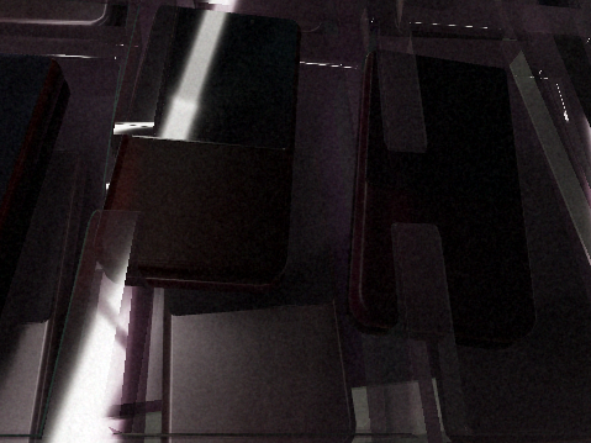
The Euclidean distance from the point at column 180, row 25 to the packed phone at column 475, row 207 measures 5 inches.
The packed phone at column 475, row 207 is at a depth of 6 inches.
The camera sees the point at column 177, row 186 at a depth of 6 inches.
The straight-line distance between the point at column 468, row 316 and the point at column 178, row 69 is 5 inches.
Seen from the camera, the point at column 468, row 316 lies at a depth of 6 inches.
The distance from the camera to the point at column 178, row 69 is 7 inches.
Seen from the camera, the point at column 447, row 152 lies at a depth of 7 inches.
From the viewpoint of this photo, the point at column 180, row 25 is 7 inches away.
